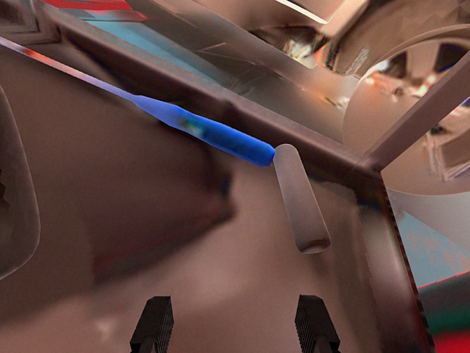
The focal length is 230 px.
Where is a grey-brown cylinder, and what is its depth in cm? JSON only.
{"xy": [310, 216], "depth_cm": 21.9}
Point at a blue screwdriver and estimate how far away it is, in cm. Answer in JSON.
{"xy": [197, 125], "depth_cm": 27.1}
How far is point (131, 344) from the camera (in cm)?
7.5
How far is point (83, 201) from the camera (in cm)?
18.9
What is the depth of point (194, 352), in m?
0.149
